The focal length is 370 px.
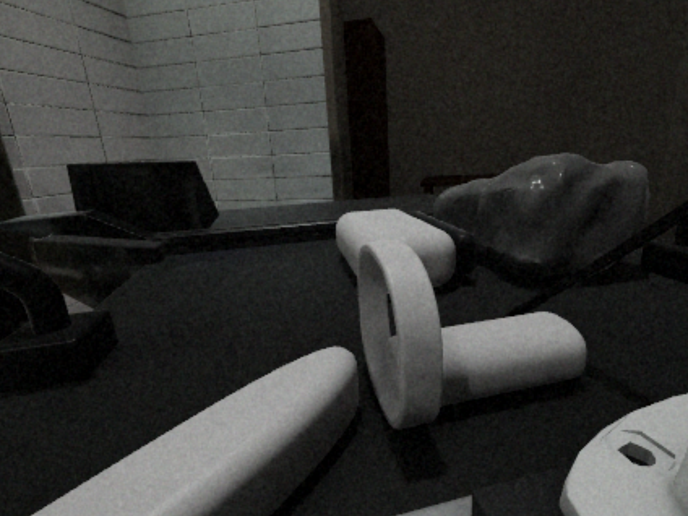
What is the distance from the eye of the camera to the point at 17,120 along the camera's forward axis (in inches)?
37.55

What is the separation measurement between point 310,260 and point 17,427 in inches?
11.97

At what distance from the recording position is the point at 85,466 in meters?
0.182

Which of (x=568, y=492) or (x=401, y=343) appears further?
(x=401, y=343)

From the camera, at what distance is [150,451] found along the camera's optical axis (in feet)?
0.445

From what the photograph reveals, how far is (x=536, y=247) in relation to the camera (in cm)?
32.0

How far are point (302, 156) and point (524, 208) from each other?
38.39 inches

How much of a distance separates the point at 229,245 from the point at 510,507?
1.669 feet

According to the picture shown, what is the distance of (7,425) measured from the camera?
21.5cm

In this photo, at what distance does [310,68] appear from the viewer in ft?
3.655

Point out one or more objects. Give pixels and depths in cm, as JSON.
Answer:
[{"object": "hand controller", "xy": [521, 362], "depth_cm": 18.4}]

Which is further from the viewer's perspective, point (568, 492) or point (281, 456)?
point (281, 456)

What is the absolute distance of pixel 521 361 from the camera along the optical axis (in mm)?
184

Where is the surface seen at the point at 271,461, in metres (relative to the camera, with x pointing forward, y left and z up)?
(0.137, 0.024, -0.072)

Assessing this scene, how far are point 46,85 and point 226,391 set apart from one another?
117.1 centimetres

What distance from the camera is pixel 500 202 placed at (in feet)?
1.164

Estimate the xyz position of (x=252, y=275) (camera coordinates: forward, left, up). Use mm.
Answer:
(432, 97, -18)
